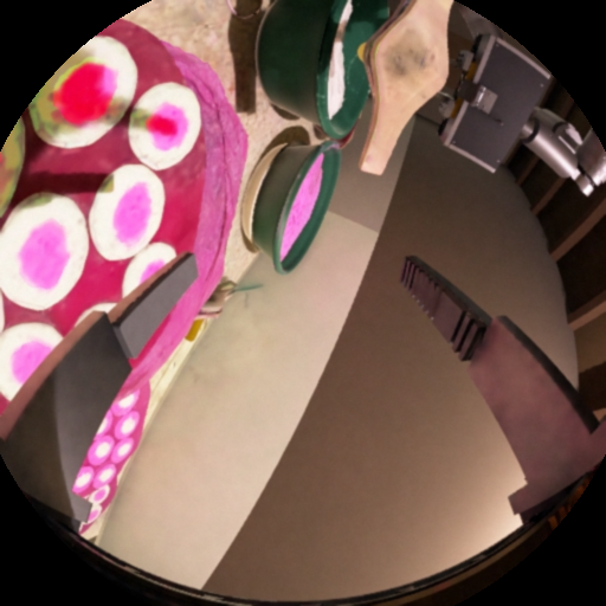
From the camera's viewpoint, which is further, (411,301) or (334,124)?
(411,301)

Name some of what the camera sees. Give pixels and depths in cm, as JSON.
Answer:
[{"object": "cream curved band", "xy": [247, 226], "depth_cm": 50.8}]

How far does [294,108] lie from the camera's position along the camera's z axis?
0.320 m

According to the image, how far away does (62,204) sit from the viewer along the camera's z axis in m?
0.087

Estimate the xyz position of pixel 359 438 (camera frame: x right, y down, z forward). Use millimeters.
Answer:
(144, 346, 516)

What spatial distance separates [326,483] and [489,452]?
58.1cm

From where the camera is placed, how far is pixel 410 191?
1050 mm

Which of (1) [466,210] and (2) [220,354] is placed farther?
(1) [466,210]

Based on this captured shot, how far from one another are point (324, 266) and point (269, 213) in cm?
33.2

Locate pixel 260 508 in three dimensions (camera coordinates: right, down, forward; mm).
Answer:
(-102, 500, 406)

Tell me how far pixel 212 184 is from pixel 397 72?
0.785ft

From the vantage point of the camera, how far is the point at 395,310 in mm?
699

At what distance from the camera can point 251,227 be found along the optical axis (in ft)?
1.638

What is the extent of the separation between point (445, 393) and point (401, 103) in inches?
28.65

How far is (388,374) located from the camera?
60.2 centimetres

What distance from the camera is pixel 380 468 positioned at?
480mm

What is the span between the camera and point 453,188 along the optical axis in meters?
1.185
